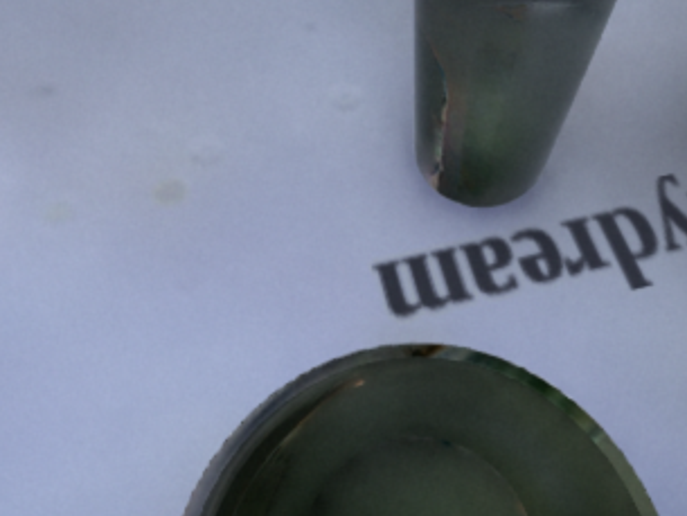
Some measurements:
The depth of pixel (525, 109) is 7.2 inches.
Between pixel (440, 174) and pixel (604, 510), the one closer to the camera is pixel (604, 510).
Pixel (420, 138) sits 9.0 inches from the camera.
